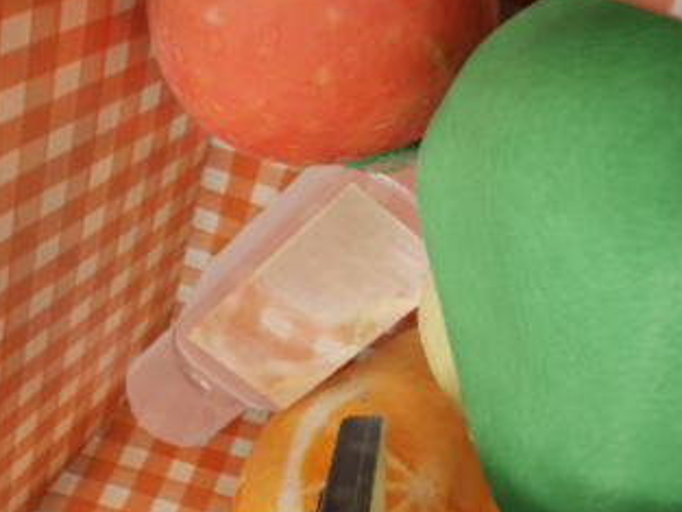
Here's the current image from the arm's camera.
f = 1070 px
Euclidean the green toy @ <643, 227>–the small translucent bottle @ <338, 251> ... 90 mm
the small translucent bottle @ <338, 251> camera depth ... 190 mm
the green toy @ <643, 227> depth (from camera) ... 105 mm
the spot at <373, 449> vs the spot at <105, 425> closest ... the spot at <373, 449>
camera proximity the spot at <55, 157> vs the spot at <556, 114> ... the spot at <556, 114>
camera-to-spot at <83, 44> distance ... 159 mm
depth reading for the spot at <16, 214> ... 164 mm
depth to the spot at <447, 99> ... 140 mm
